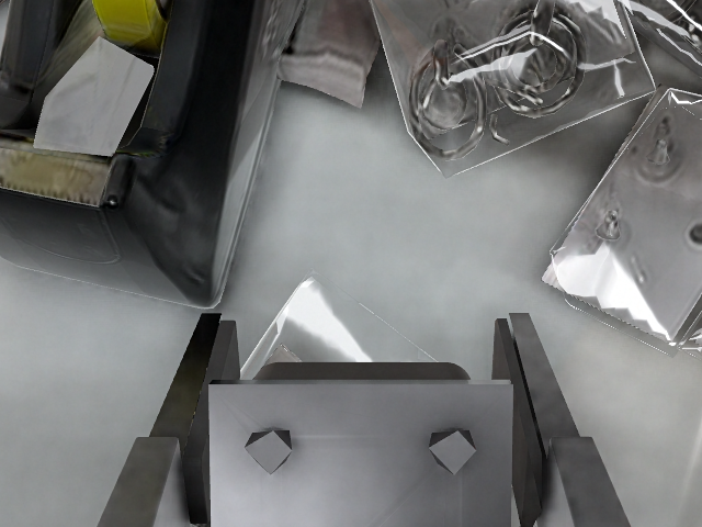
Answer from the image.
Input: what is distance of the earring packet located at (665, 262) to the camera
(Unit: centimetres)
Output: About 19.5 centimetres
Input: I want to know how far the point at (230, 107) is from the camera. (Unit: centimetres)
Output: About 19.3 centimetres
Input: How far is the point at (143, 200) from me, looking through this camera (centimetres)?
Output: About 17.2 centimetres
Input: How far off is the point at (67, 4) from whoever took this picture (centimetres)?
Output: About 18.8 centimetres
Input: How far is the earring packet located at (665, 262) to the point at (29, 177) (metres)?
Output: About 0.137 metres
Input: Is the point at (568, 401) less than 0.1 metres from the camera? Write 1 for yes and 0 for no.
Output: 0
